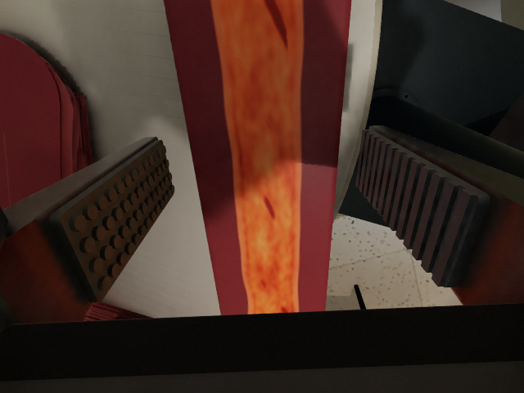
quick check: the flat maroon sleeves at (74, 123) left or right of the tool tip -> left
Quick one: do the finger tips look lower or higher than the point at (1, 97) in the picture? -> lower
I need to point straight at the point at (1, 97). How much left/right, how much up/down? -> 150 mm to the left, then 17 mm up
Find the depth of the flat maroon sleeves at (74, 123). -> 156 mm
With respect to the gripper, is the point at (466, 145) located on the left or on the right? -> right
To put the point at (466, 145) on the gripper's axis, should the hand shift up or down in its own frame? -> down
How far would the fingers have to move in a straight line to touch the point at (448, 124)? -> 391 mm
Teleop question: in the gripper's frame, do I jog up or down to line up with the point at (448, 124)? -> down
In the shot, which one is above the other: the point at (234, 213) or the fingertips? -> the fingertips
